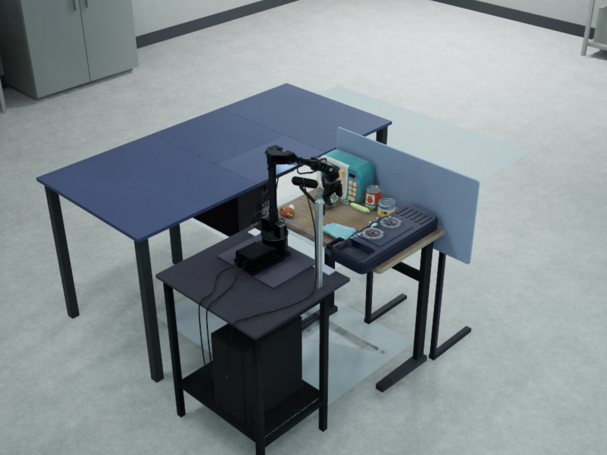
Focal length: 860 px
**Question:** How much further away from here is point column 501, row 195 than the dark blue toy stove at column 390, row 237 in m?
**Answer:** Just about 1.77 meters.

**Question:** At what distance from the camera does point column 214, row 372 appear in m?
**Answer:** Approximately 3.14 meters.

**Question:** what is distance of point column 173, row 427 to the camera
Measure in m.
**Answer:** Roughly 3.37 meters from the viewpoint.

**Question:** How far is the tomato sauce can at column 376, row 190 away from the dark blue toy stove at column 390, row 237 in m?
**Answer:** Estimated: 0.31 meters.

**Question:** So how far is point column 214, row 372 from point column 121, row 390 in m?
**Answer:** Straight line: 0.62 meters.

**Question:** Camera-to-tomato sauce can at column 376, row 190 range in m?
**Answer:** Estimated at 3.46 meters.

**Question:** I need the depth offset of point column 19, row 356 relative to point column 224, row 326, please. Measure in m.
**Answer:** Point column 19, row 356 is 0.66 meters farther back.

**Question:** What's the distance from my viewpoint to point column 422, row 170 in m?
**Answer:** About 3.33 meters.

